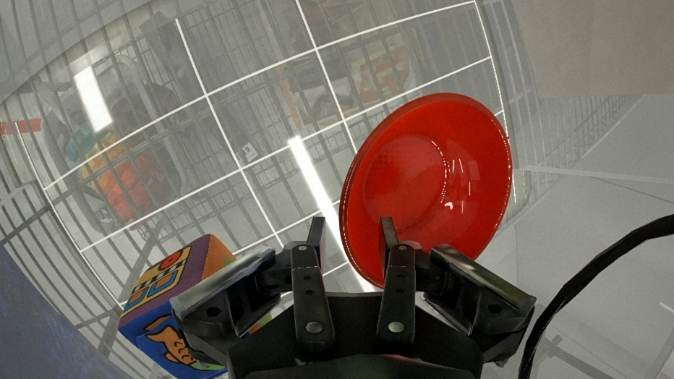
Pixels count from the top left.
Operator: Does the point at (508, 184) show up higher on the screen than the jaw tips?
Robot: yes
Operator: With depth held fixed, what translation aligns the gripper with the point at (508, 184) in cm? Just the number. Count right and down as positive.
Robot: [+13.7, -0.8]
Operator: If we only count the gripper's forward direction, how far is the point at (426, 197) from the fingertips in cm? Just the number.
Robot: 8.9
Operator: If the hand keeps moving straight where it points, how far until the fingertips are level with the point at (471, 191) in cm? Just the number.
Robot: 8.4
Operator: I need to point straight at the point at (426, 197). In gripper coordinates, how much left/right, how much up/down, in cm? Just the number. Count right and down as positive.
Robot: [+6.9, +1.2]
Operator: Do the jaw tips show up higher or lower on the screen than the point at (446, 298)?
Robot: higher
